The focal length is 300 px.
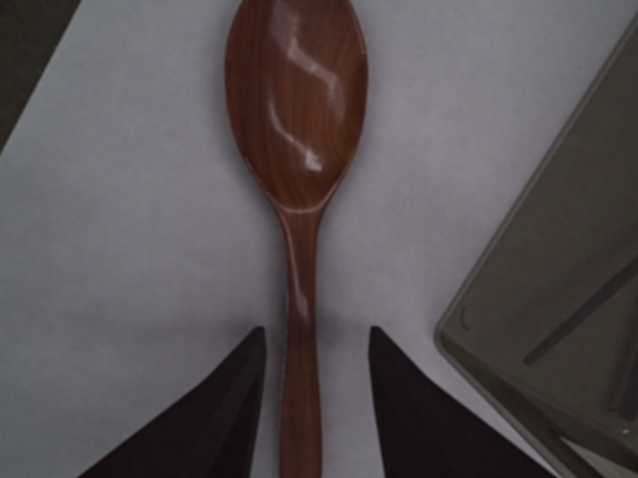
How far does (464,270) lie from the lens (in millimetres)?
128

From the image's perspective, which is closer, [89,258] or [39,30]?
[89,258]

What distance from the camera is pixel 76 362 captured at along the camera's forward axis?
105 mm

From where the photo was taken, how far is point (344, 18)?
84 mm

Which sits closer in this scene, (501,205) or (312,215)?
(312,215)

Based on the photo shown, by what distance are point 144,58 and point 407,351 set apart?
0.467 ft

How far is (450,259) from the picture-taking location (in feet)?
0.412

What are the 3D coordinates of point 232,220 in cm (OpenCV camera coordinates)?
(-3.0, -0.6, 10.5)

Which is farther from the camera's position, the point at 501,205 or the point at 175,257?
the point at 501,205

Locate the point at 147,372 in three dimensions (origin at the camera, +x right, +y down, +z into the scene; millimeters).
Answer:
(-61, 48, 110)

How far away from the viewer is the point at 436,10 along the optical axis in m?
0.104

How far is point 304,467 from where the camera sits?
12.6cm

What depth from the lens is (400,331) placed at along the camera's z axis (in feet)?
0.420

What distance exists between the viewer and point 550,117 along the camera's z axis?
121 millimetres

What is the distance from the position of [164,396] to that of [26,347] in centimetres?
4.6

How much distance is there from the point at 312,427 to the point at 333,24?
141 mm

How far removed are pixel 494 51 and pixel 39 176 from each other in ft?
0.521
